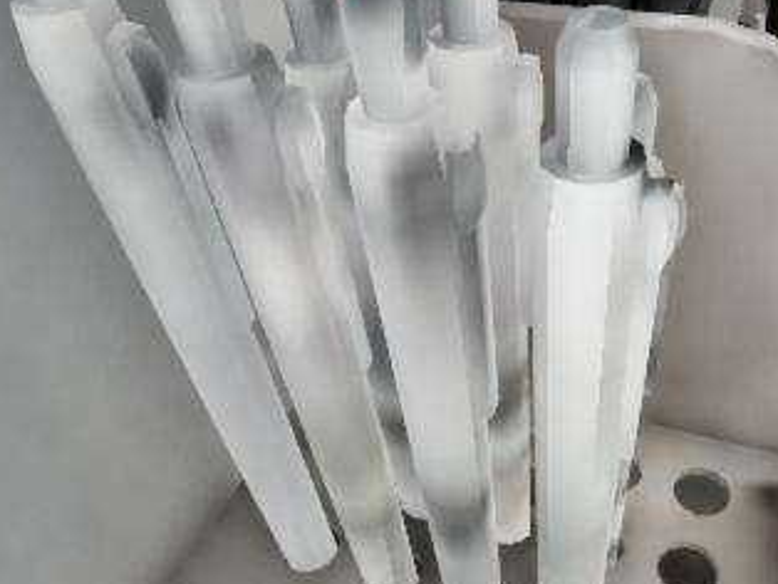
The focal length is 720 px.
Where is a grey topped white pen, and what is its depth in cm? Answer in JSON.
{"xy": [585, 407], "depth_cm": 8.4}
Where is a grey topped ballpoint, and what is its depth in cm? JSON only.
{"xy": [184, 261], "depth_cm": 9.6}
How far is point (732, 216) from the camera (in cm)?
12.9
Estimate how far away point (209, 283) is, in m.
0.100
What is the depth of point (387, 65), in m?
0.063
